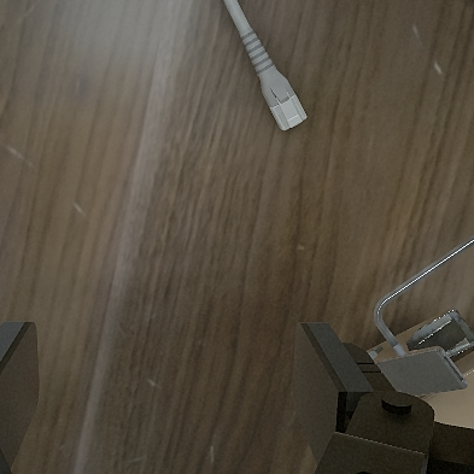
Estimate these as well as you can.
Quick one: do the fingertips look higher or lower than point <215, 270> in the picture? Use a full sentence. In the picture, the fingertips appear lower than point <215, 270>.
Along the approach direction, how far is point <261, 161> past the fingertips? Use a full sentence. Looking down the gripper's axis, the fingertips are behind point <261, 161> by 135 millimeters.
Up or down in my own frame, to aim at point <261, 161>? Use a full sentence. In my own camera frame, to point at point <261, 161> I have to go up.
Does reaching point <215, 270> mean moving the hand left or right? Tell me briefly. To reach point <215, 270>, the hand has to go right.
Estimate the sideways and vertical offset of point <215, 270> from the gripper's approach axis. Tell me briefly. Shift 21 millimeters to the right and 18 millimeters down.
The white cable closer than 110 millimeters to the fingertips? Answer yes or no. No.
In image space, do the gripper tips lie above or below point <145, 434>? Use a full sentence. In the photo, the gripper tips are above point <145, 434>.
